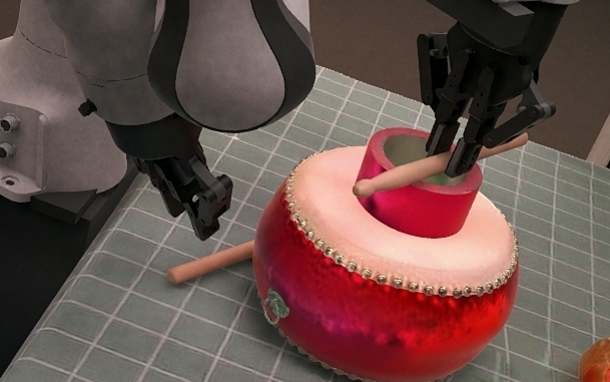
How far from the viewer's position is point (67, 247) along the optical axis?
0.977 metres

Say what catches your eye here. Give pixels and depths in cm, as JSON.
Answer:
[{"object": "wooden drumstick", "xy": [196, 267], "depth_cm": 91.5}, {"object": "red drum", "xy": [317, 229], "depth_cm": 82.5}]

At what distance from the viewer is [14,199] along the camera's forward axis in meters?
0.933

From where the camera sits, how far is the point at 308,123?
1.228 metres

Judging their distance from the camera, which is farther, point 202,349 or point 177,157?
point 202,349

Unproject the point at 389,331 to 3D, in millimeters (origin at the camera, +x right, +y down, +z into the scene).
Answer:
(68, 114, 809)

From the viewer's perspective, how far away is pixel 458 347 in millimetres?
835

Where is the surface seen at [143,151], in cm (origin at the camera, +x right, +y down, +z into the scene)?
(-12.1, -2.9, 75.2)

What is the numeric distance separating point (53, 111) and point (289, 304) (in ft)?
0.934

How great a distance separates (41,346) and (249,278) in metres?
0.220

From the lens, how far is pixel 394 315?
0.804 meters

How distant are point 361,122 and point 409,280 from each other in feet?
1.633

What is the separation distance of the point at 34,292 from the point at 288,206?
1.056 ft

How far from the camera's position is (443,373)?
0.865m

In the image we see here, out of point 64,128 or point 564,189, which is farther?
point 564,189

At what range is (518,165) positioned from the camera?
129.4 cm

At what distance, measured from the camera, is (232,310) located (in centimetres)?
90.0

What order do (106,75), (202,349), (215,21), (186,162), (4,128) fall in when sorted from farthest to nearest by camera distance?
(4,128) → (202,349) → (186,162) → (106,75) → (215,21)
